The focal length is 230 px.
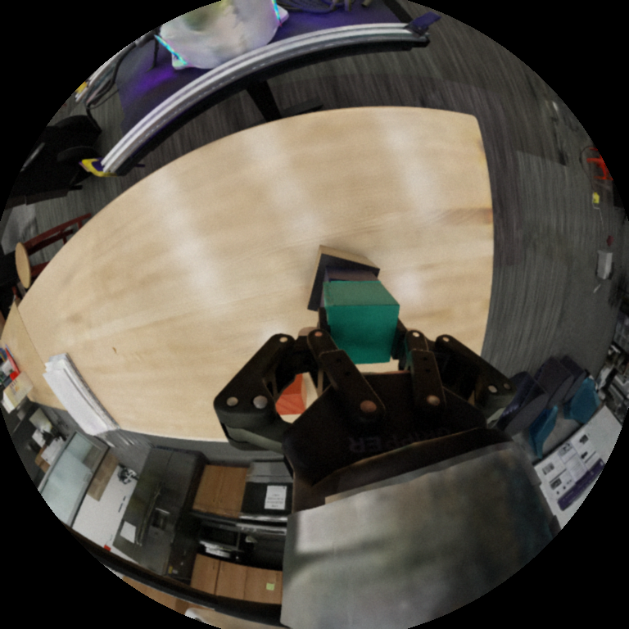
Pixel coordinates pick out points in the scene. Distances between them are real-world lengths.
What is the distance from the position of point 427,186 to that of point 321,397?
1.003ft

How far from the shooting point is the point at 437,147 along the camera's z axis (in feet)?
0.725

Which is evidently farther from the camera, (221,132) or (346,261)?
(221,132)

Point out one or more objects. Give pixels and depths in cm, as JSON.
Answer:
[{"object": "green block", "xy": [356, 314], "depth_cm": 13.3}, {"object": "black block", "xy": [317, 279], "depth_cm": 23.8}]

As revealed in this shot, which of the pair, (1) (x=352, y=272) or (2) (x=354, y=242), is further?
(2) (x=354, y=242)

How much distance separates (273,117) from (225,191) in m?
0.972

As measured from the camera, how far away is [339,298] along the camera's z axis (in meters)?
0.140

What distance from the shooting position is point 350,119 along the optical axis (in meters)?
0.212

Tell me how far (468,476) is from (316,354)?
8.5 centimetres

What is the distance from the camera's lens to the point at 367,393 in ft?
0.250

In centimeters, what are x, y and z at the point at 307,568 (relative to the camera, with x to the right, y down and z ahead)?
(-0.1, 4.8, 2.3)

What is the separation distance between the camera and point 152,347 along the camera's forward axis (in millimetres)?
364

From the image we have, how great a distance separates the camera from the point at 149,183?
0.237 meters

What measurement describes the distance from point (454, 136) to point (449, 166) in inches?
2.15

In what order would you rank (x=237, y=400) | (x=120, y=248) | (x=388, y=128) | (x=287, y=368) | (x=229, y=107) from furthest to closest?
(x=229, y=107)
(x=120, y=248)
(x=388, y=128)
(x=287, y=368)
(x=237, y=400)

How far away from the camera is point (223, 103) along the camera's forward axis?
84.2 cm

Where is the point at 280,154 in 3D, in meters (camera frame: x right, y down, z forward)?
(-0.043, -0.204, 0.235)

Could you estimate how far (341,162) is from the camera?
0.788ft
